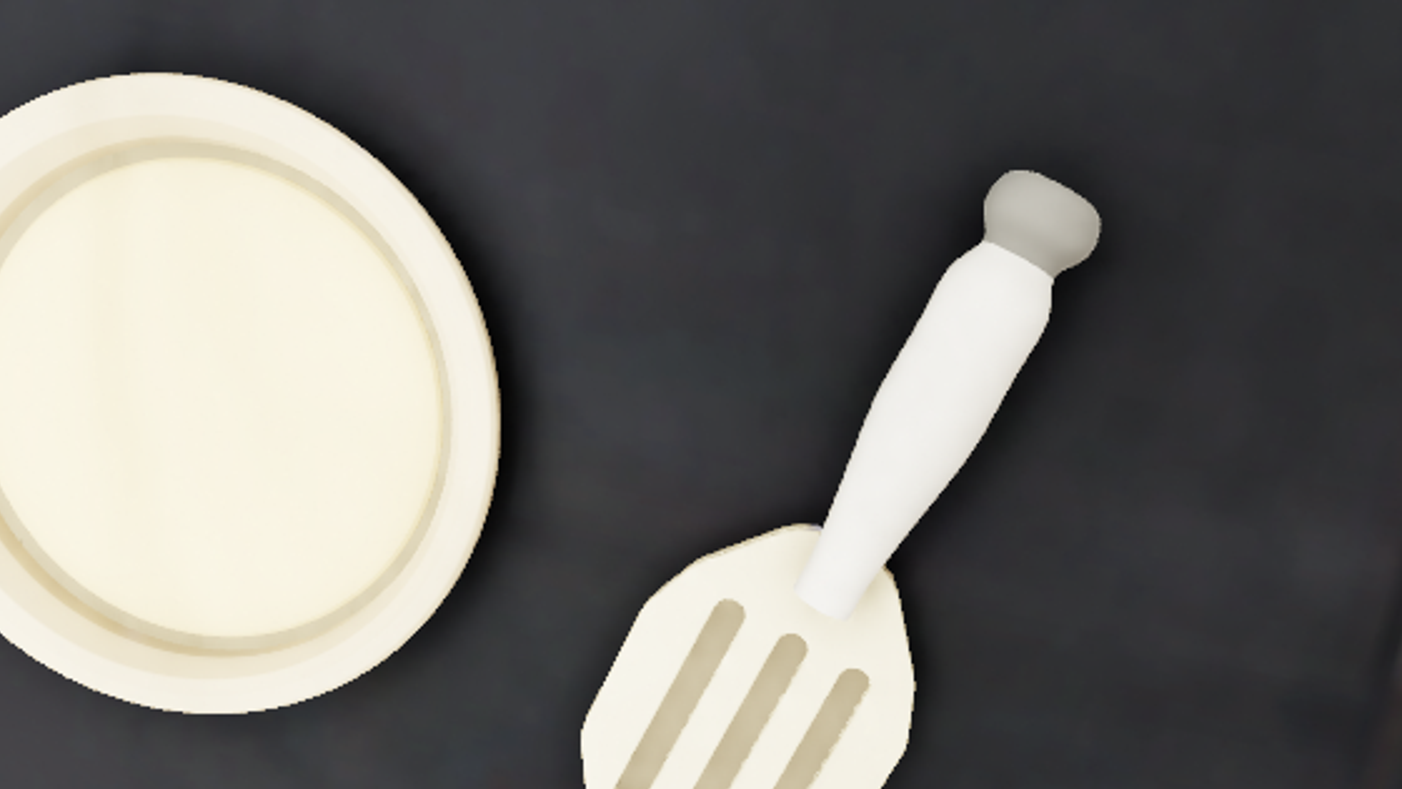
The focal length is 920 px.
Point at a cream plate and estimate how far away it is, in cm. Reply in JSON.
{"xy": [148, 527], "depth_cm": 19.8}
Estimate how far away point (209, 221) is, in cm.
18.9
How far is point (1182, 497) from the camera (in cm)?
19.3
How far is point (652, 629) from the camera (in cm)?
19.5
